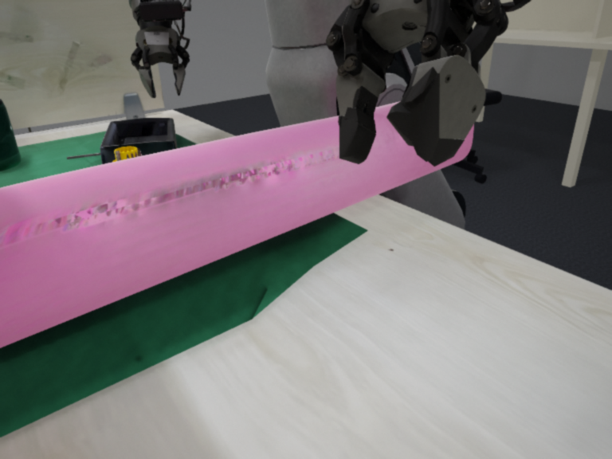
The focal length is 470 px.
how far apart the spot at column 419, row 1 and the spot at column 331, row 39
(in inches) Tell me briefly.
Roughly 2.3in.
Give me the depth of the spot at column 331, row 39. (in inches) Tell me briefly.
I'd estimate 11.1in.
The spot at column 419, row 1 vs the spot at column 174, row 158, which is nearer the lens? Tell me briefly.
The spot at column 419, row 1.
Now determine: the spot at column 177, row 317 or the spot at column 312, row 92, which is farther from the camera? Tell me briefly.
The spot at column 312, row 92 lies farther out.
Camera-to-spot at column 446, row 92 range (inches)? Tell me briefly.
Somewhere near 8.9in.
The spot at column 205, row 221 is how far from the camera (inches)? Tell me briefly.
About 16.6in.
